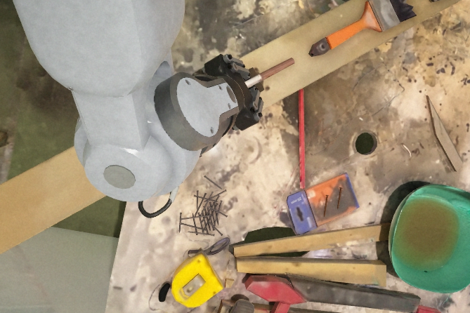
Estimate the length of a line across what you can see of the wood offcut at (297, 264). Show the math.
True size ≈ 25.2 cm
Edge pixels: (235, 258), (386, 273)
Size in pixels = √((386 − 235)² + (273 − 258)²) = 152 px
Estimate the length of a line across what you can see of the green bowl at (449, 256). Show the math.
True size ≈ 17.2 cm
Edge pixels: (425, 290), (450, 186)
Size in pixels = √((450 − 425)² + (290 − 186)²) = 107 px
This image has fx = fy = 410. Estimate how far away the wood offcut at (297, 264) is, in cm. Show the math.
Distance from the camera = focal length × true size ÷ size in pixels = 410 × 25.2 ÷ 152 = 68.0 cm
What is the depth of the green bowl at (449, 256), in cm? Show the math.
Distance from the camera = focal length × true size ÷ size in pixels = 410 × 17.2 ÷ 107 = 65.9 cm
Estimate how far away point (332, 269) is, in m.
0.66
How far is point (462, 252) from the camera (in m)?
0.70
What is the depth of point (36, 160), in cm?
119.1
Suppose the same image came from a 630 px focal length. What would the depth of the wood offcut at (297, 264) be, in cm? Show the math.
Distance from the camera = focal length × true size ÷ size in pixels = 630 × 25.2 ÷ 152 = 104.4 cm
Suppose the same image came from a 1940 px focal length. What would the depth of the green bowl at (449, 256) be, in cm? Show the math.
Distance from the camera = focal length × true size ÷ size in pixels = 1940 × 17.2 ÷ 107 = 311.9 cm
